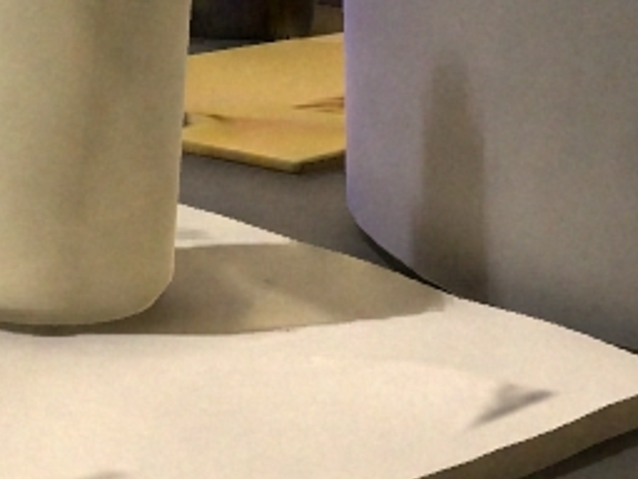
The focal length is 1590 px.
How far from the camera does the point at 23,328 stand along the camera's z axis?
20.8 cm

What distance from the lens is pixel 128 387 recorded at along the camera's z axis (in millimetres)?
190

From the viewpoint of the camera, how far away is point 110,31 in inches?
7.76

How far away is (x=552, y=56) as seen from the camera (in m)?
0.225

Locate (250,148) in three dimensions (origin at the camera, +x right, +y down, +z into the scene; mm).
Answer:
(-14, -18, 327)

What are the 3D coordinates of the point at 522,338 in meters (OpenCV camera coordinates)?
(0.028, 0.014, 0.222)

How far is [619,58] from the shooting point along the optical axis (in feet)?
0.717

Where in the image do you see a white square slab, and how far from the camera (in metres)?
(225,427), 0.183 metres

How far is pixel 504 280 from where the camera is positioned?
24.1cm

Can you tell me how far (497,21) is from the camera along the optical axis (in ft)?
0.756

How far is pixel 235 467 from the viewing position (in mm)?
171
